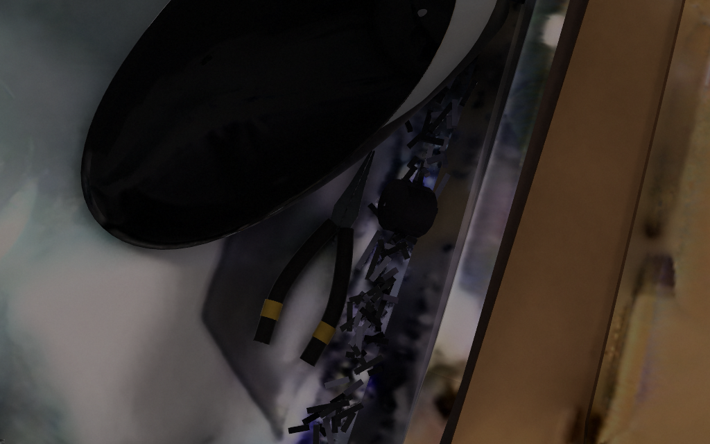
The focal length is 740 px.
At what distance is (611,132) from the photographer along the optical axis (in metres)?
0.415

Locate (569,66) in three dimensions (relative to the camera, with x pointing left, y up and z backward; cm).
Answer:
(-12.2, 8.9, -42.3)

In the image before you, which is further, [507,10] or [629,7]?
[629,7]

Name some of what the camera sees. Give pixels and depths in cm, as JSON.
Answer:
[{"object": "dark pliers", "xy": [266, 325], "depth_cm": 38.5}]

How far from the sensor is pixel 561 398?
1.257 ft

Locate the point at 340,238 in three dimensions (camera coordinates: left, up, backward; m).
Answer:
(0.008, -0.009, -0.397)

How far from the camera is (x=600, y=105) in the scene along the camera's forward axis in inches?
16.47

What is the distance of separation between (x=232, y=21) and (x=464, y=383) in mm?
227

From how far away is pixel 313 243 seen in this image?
1.295 ft

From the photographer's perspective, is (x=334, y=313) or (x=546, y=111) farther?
(x=546, y=111)

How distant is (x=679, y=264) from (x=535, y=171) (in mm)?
90

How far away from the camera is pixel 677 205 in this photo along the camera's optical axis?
1.315ft

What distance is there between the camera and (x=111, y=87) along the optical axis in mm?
386

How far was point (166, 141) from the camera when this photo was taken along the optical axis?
0.406 m

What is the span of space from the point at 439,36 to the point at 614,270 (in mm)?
156

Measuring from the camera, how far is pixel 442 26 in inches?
15.35

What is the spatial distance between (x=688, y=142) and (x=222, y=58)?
0.259 metres
